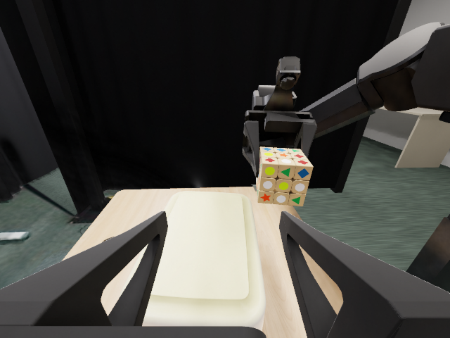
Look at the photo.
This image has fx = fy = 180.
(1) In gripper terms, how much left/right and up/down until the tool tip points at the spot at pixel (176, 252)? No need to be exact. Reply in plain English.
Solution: 7 centimeters to the left and 13 centimeters down in the tool frame.
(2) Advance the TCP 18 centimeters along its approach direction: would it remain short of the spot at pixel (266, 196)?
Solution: no
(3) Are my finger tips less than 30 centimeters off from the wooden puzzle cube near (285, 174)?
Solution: yes
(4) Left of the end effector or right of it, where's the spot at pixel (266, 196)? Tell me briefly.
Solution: I'd say right.
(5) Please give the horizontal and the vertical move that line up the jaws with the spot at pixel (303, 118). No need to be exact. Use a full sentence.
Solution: Move the gripper 12 centimeters to the right and 3 centimeters up.
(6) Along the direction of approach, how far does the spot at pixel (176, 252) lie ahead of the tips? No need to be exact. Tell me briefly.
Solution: 8 centimeters along the approach axis.
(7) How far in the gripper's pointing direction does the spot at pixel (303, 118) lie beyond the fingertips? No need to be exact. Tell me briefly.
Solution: Around 19 centimeters forward.
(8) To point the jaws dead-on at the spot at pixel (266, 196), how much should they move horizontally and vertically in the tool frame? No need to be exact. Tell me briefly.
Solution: Move 5 centimeters to the right and 5 centimeters down.
